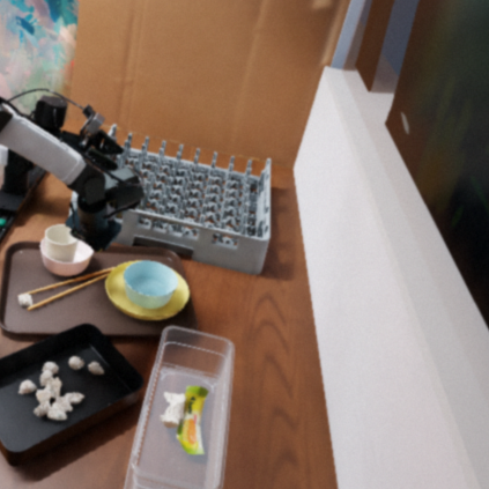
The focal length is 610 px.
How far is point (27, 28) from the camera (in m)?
2.01
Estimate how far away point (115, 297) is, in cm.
131.2
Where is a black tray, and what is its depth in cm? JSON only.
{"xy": [17, 417], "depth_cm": 101.4}
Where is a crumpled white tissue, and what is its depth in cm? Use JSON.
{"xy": [171, 415], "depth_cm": 104.6}
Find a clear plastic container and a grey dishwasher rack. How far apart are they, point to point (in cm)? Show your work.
Clear plastic container: pixel (205, 356), depth ≈ 113.5 cm
Grey dishwasher rack: pixel (212, 251), depth ≈ 146.9 cm
Gap across the image ≈ 16.2 cm
Depth gap = 146.9 - 113.5 = 33.4 cm
Total distance = √(gap across the image² + depth gap²) = √(16.2² + 33.4²) = 37.1 cm
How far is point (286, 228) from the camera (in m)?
1.70
